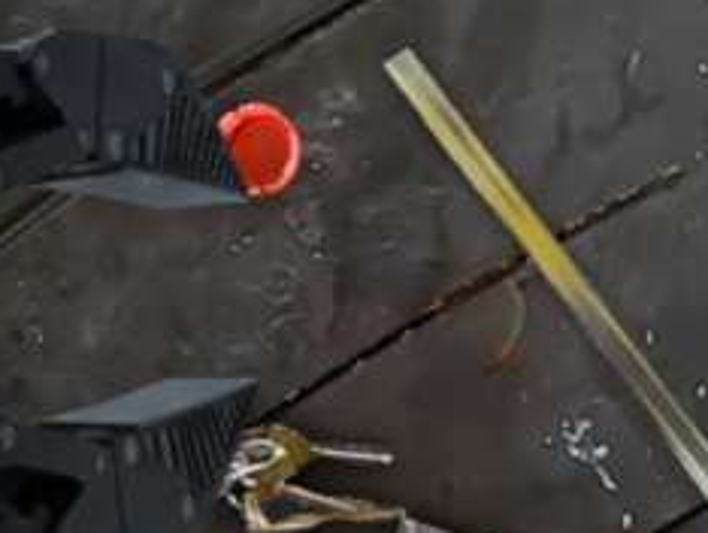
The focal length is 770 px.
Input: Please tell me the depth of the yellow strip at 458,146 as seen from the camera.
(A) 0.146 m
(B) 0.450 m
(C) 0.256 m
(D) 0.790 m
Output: (C)
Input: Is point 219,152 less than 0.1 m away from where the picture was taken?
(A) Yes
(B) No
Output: (B)
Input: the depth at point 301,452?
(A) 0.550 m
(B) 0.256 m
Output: (B)
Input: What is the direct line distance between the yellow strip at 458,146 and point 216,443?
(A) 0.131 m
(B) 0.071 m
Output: (A)
